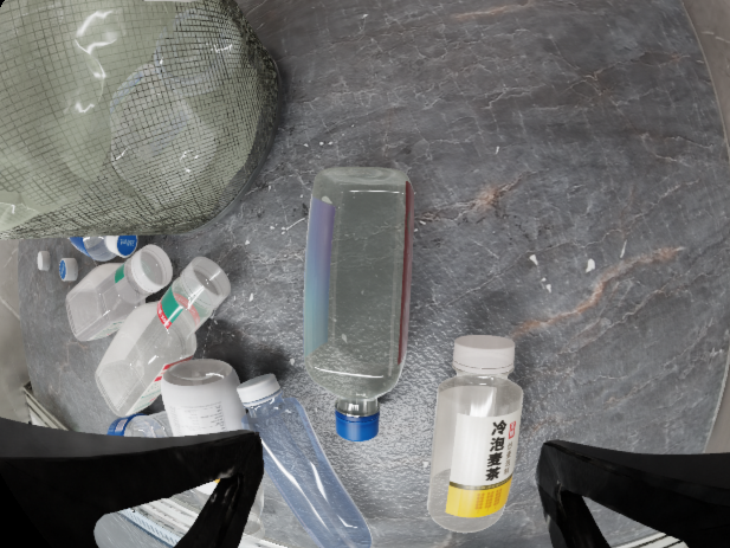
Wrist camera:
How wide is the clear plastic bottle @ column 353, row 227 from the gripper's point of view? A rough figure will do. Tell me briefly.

Roughly 0.06 m.

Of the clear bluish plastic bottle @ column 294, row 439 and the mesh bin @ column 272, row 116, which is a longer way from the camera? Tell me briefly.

The mesh bin, by depth.

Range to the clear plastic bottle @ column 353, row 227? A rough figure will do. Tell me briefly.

Around 0.18 m.

